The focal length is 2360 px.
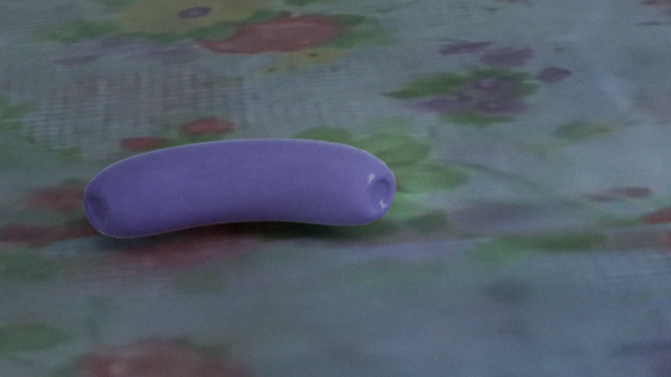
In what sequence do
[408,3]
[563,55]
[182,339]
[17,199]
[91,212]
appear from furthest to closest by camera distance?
[408,3] → [563,55] → [17,199] → [91,212] → [182,339]

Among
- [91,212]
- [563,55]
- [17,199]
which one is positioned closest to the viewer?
[91,212]

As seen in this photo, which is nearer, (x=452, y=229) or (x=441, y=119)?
(x=452, y=229)

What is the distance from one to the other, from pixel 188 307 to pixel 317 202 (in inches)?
1.72

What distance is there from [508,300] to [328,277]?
42mm

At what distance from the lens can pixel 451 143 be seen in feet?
1.940

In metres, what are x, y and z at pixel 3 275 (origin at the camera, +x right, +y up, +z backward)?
(-0.074, -0.019, -0.523)

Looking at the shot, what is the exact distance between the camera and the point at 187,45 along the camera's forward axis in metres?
0.679

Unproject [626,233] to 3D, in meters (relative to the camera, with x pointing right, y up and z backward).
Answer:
(0.065, -0.010, -0.528)

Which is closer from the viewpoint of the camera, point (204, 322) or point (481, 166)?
point (204, 322)

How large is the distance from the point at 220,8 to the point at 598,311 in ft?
0.840

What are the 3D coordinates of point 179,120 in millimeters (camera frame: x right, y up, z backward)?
(-41, 18, -616)

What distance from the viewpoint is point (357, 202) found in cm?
52.2

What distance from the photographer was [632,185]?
557 mm

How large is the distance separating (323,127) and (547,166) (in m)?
0.064

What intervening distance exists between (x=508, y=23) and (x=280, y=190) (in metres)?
0.174

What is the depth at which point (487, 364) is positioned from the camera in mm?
464

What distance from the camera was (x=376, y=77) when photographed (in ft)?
2.111

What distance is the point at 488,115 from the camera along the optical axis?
2.006 ft

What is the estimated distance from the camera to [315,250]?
1.727ft

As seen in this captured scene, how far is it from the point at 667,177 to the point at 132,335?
0.145 meters

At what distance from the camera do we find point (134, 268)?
522 mm

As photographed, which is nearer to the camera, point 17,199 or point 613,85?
point 17,199
